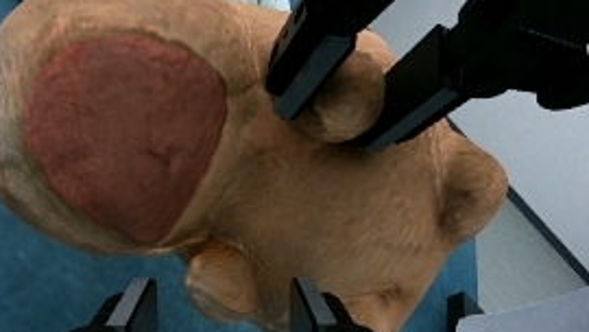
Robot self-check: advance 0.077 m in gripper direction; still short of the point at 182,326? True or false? true
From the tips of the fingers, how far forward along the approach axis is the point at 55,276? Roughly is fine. approx. 0.15 m
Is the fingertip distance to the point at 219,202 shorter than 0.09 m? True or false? true
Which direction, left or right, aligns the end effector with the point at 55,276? left
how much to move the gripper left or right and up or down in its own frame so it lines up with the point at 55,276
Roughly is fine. left 0.11 m, then down 0.04 m
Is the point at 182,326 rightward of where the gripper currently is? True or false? false
